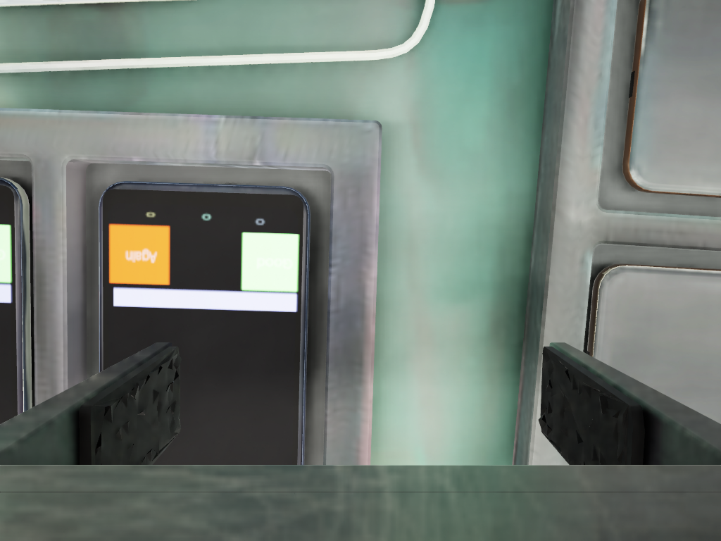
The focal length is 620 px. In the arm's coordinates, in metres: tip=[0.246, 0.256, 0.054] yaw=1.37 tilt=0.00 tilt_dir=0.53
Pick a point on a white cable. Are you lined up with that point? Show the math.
White cable: pixel (386, 54)
Where the gripper would land: (360, 344)
Error right in the image: about 0.009 m
Error up in the image: about 0.101 m
Image right, in the arm's axes = (cos(yaw), sin(yaw)) = (cos(1.37), sin(1.37)) = (0.199, 0.980)
Image up, in the arm's axes = (-sin(yaw), cos(yaw)) = (-0.980, 0.199)
Move = error right * image right + error up * image up = 0.009 * (0.199, 0.980) + 0.101 * (-0.980, 0.199) = (-0.097, 0.029) m
Target = tip + move = (0.246, 0.256) + (-0.097, 0.029) = (0.149, 0.285) m
Distance to move = sqrt((-0.097)^2 + 0.029^2) = 0.101 m
Lined up (within 0.02 m)? 0.101 >= 0.02, so no
